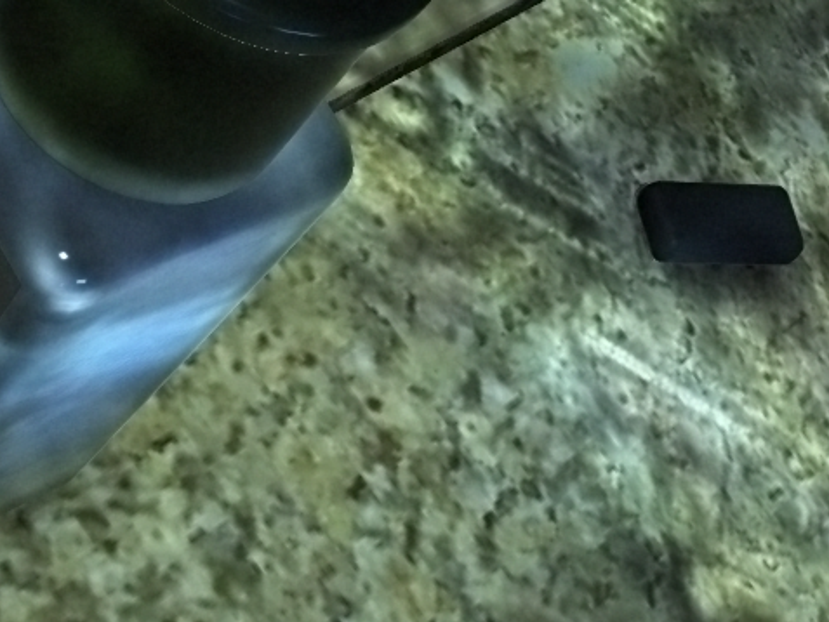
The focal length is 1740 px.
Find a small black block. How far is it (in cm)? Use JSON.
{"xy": [708, 216], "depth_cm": 42.8}
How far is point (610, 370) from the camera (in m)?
0.41
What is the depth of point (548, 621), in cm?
37.4
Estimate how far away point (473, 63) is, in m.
0.43
